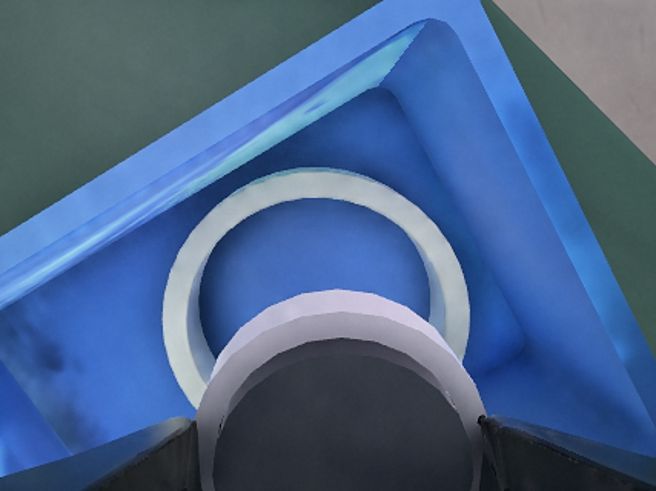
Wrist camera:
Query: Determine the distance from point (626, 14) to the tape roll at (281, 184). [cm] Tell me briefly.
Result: A straight line from point (626, 14) to the tape roll at (281, 184) would be 89.2 cm long.
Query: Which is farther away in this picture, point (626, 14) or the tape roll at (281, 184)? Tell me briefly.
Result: Comparing the tape roll at (281, 184) and point (626, 14), the more distant object is point (626, 14).
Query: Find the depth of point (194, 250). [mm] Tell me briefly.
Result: The distance between the lens and point (194, 250) is 148 mm.
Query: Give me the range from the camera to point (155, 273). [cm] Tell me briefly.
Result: In camera coordinates, point (155, 273) has a depth of 16.7 cm.
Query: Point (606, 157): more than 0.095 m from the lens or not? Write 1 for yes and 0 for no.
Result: 1
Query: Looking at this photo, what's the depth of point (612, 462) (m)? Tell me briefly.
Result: Measured from the camera, point (612, 462) is 0.062 m away.
